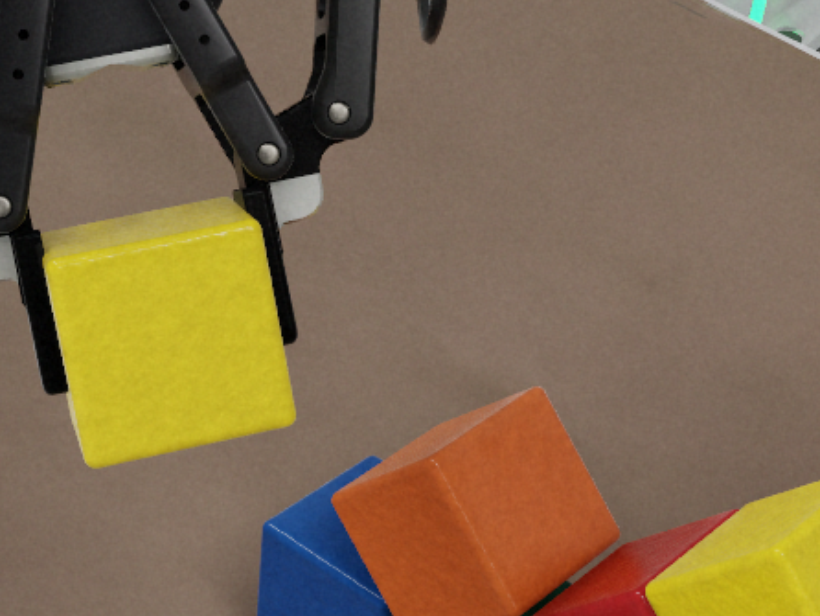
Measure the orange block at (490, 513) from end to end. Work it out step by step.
Physical size ~ 6.6 cm
Endpoints: (373, 578), (583, 463)
Apparent size = sqrt((583 - 373)**2 + (578 - 463)**2) = 239 px
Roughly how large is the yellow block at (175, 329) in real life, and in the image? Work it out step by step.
Physical size ~ 4.9 cm
Endpoints: (60, 352), (277, 309)
Apparent size = sqrt((277 - 60)**2 + (352 - 309)**2) = 221 px
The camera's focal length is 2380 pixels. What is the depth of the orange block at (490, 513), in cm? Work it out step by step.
Depth = focal length * physical size / apparent size = 2380 * 6.6 / 239 = 65.7 cm
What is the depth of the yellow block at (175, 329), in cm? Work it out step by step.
Depth = focal length * physical size / apparent size = 2380 * 4.9 / 221 = 52.8 cm
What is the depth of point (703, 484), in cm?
80.1
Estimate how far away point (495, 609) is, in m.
0.632
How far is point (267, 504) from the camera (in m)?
0.770
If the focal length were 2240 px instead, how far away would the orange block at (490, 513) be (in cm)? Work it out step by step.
Depth = focal length * physical size / apparent size = 2240 * 6.6 / 239 = 61.9 cm
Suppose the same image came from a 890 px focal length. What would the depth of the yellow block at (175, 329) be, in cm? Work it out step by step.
Depth = focal length * physical size / apparent size = 890 * 4.9 / 221 = 19.7 cm
